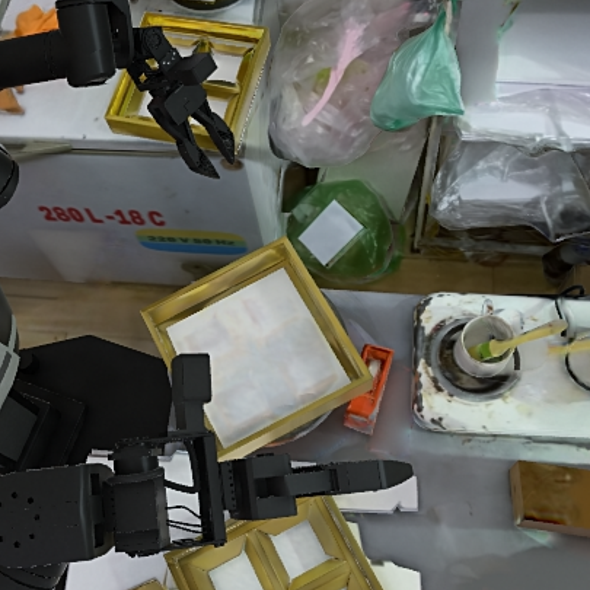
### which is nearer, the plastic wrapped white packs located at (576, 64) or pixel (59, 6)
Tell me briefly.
Pixel (59, 6), I think.

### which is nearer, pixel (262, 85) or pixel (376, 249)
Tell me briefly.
Pixel (262, 85), I think.

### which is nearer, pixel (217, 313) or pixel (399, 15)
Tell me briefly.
Pixel (217, 313), I think.

